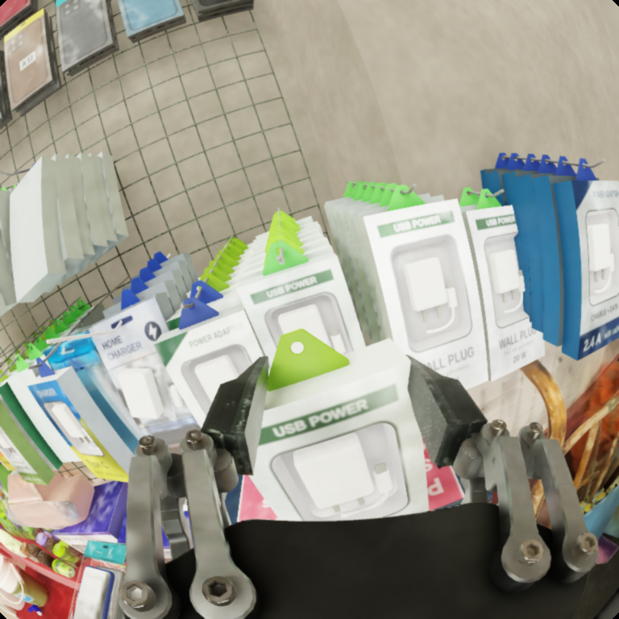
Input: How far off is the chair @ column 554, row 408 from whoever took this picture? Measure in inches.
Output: 11.9 in
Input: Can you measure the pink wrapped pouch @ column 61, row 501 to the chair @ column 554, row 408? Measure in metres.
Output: 0.814 m
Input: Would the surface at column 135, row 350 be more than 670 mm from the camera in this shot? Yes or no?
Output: No
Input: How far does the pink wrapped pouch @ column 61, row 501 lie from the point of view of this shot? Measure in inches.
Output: 12.8 in
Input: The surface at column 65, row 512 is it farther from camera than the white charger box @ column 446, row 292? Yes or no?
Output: Yes
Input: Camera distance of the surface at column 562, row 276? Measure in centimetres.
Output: 22.7 cm
